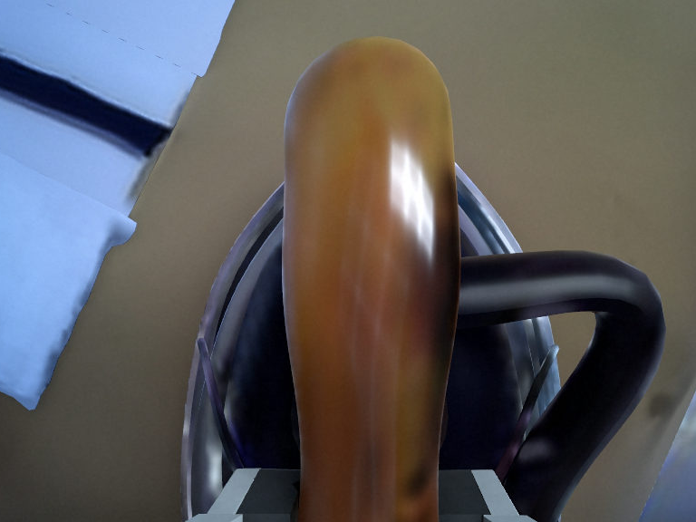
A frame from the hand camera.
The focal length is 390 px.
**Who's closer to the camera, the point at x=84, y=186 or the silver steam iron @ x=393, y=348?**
The silver steam iron @ x=393, y=348.

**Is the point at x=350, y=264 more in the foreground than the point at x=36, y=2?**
Yes.

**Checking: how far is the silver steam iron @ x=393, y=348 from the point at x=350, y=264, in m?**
About 0.014 m.

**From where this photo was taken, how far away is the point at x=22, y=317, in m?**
About 0.222 m.

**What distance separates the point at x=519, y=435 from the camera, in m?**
About 0.111 m.

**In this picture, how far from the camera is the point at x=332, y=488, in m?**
About 0.061 m.

